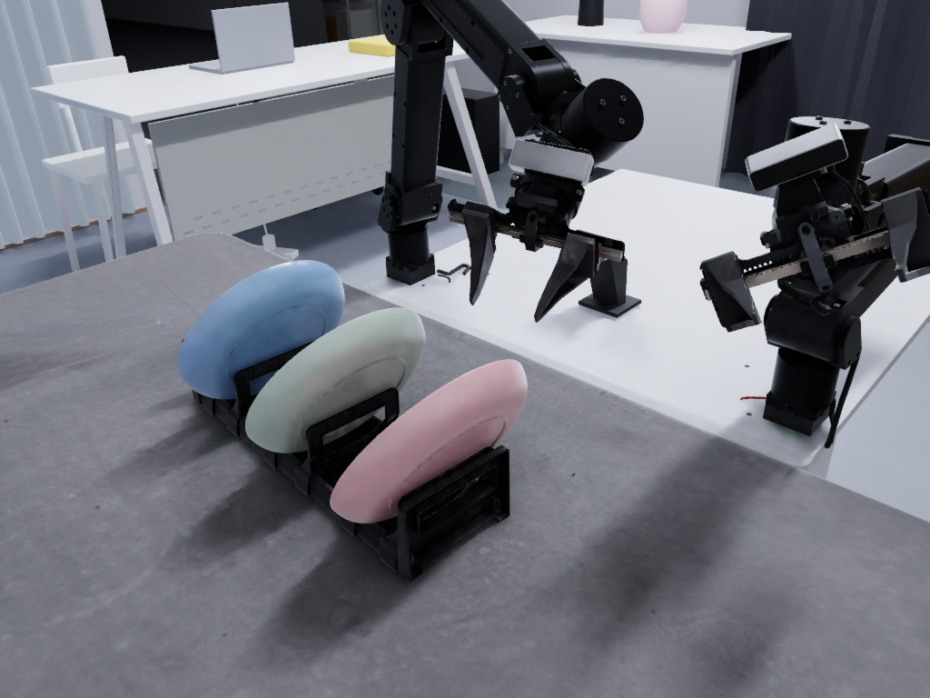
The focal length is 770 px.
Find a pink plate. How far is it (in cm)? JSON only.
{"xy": [463, 425], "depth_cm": 58.0}
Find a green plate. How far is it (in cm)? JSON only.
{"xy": [380, 354], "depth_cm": 68.5}
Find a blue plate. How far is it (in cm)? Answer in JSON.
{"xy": [268, 305], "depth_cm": 75.4}
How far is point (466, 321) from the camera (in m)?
1.055
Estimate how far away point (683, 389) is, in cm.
88.7
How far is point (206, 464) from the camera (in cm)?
78.9
